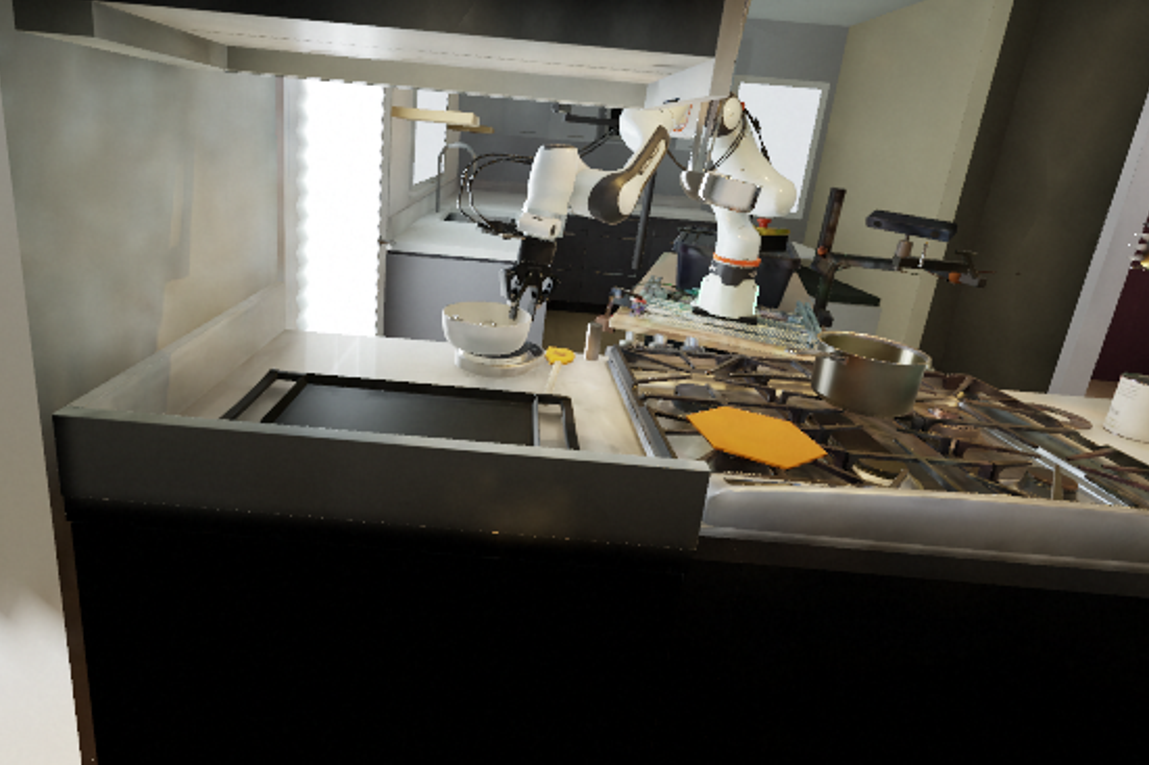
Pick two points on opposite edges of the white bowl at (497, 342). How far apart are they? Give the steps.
Physical size ~ 16.7 cm
Opposite edges: (442, 327), (529, 327)
Apparent size = 529 - 442 = 87 px
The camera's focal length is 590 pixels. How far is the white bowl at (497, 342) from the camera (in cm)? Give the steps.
Depth = focal length * physical size / apparent size = 590 * 16.7 / 87 = 113.3 cm
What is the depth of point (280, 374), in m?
1.01
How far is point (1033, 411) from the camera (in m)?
1.09
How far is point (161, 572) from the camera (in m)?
0.72
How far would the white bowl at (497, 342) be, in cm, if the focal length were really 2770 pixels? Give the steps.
Depth = focal length * physical size / apparent size = 2770 * 16.7 / 87 = 531.7 cm
